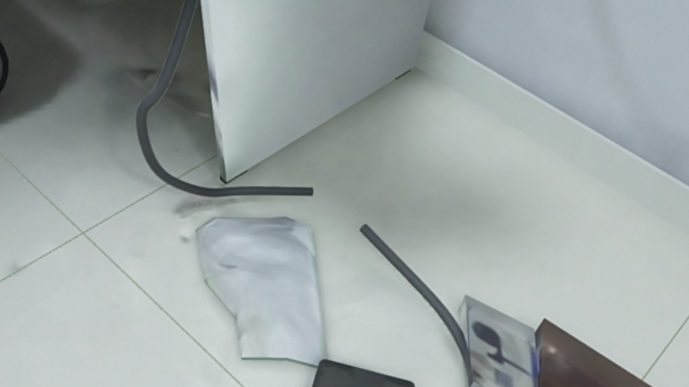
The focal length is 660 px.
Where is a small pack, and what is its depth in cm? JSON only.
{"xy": [508, 381], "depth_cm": 82.4}
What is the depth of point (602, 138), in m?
1.078
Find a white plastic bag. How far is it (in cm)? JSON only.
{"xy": [260, 285], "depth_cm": 88.1}
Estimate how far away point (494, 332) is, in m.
0.866
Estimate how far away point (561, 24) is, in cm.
102.7
